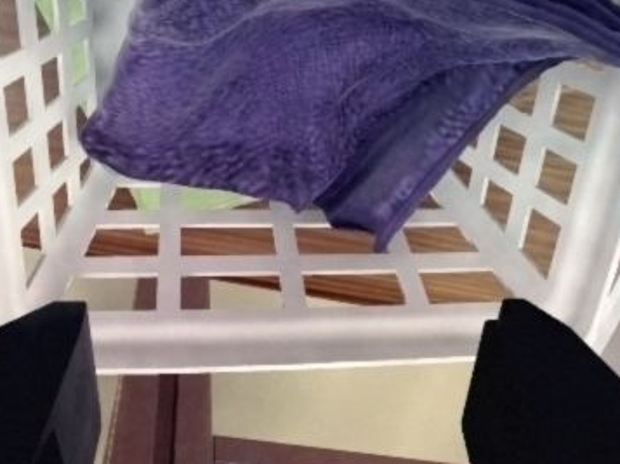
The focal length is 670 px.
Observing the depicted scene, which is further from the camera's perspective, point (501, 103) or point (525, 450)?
point (501, 103)

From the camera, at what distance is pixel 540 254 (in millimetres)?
253

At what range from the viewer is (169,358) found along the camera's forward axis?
15.9cm

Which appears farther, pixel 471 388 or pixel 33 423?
pixel 471 388

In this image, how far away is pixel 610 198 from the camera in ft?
0.538

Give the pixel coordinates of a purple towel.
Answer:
(313, 47)

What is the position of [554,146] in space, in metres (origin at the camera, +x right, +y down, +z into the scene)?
(0.060, -0.021, 0.171)

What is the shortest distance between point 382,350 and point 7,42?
0.449ft

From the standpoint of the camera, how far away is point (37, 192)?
155 millimetres

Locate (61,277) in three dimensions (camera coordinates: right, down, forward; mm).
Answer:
(-63, 12, 168)

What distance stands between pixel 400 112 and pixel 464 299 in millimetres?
95

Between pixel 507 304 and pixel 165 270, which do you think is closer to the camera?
pixel 507 304

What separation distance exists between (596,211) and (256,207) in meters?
0.105

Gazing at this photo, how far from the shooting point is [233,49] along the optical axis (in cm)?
14.4

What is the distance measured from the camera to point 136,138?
0.165 metres

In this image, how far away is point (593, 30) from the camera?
0.425 ft

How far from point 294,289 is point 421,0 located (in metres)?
0.079

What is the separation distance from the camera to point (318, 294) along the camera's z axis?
24.8 cm
